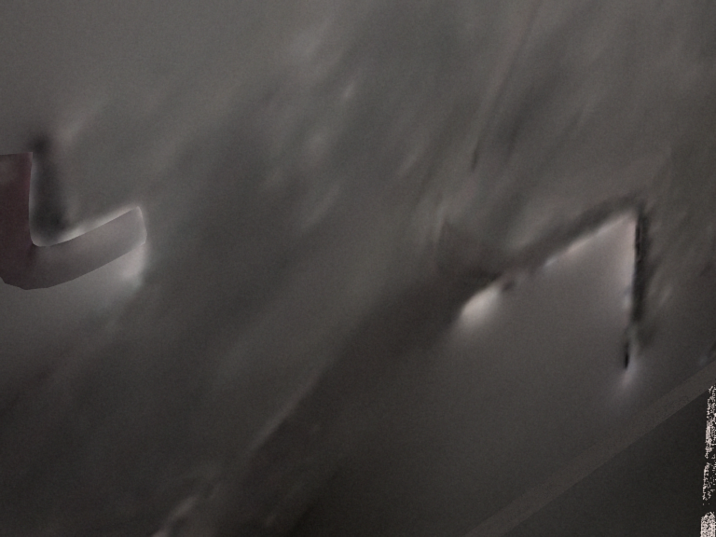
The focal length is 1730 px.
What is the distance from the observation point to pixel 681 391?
2.553 ft

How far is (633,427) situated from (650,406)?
0.013 m

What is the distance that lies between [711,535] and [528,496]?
0.169m

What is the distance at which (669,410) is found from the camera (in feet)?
2.547

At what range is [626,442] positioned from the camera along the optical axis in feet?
2.488

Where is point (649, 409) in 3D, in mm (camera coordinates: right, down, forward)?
(129, 62, 763)

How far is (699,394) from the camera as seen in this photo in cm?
79.1

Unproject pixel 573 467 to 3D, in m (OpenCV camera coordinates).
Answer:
(0.092, 0.085, 0.735)

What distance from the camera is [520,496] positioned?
0.713 metres

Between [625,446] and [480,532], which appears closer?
[480,532]

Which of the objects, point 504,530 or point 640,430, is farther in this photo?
point 640,430

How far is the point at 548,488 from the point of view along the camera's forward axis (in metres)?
0.726

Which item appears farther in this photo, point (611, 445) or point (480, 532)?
point (611, 445)

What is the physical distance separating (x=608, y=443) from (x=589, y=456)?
0.041 feet

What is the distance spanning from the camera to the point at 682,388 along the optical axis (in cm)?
77.8

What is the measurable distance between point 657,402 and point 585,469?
2.00 inches

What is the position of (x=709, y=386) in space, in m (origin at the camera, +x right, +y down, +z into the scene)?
(0.161, 0.054, 0.794)

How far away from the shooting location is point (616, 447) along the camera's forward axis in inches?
29.70

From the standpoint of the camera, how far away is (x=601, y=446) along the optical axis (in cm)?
74.5

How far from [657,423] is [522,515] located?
0.299ft
